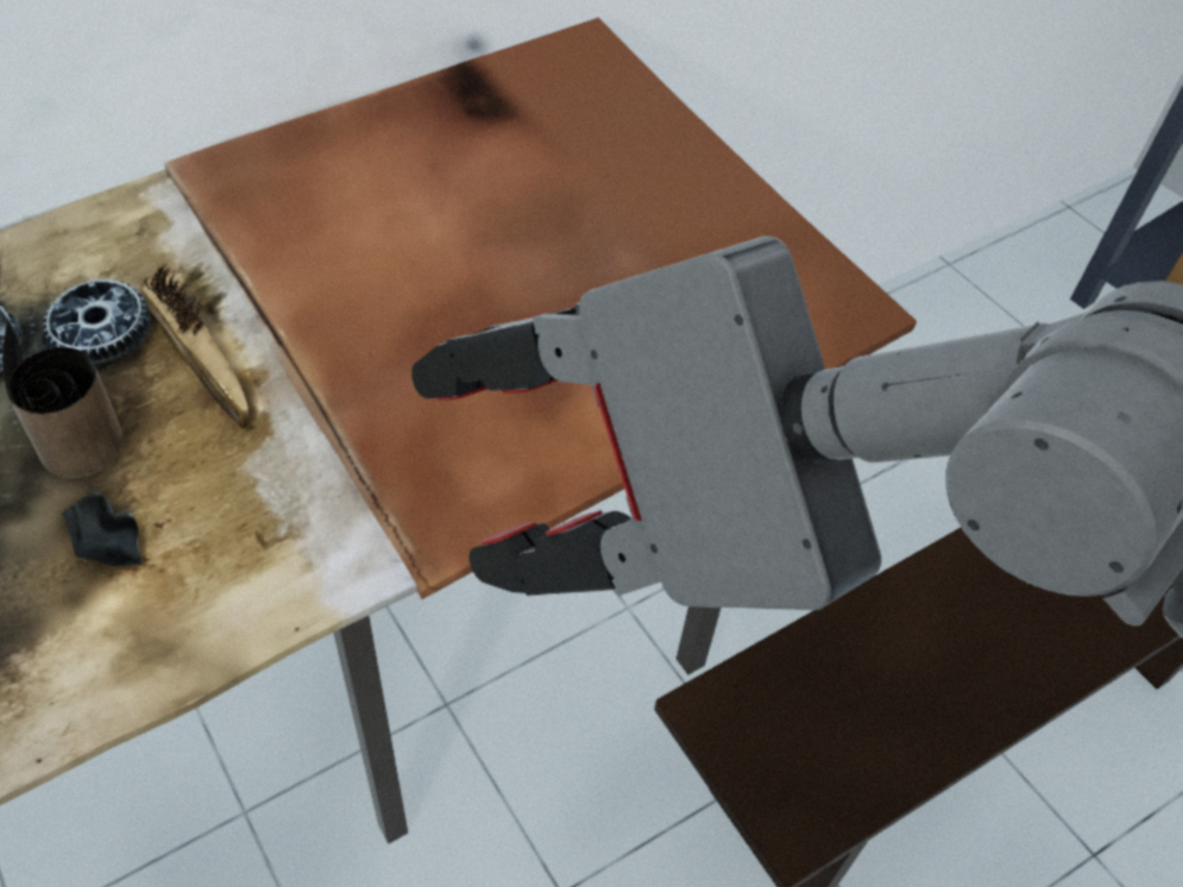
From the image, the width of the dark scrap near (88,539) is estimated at 0.057 metres.
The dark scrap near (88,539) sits 1.057 metres from the camera.
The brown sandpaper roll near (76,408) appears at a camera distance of 1.043 metres.
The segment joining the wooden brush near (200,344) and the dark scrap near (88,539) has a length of 0.226 metres.
